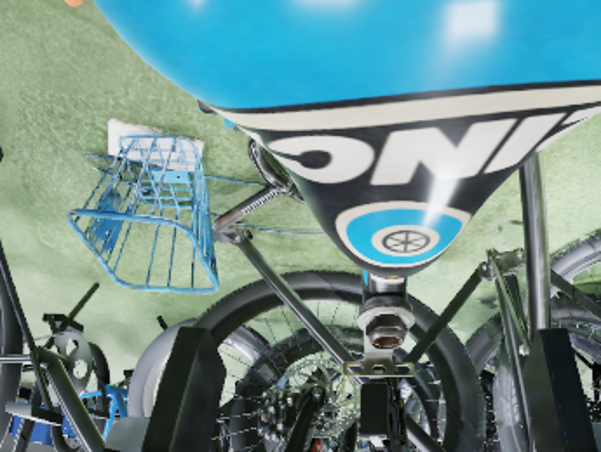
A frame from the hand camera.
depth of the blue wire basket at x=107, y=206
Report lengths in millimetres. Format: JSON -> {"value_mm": 742}
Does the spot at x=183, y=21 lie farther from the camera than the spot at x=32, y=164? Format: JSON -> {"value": false}
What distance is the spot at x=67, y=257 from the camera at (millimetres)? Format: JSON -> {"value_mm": 1141}
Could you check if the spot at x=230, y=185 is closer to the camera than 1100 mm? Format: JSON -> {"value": true}
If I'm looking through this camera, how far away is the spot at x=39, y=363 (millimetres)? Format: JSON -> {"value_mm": 859}
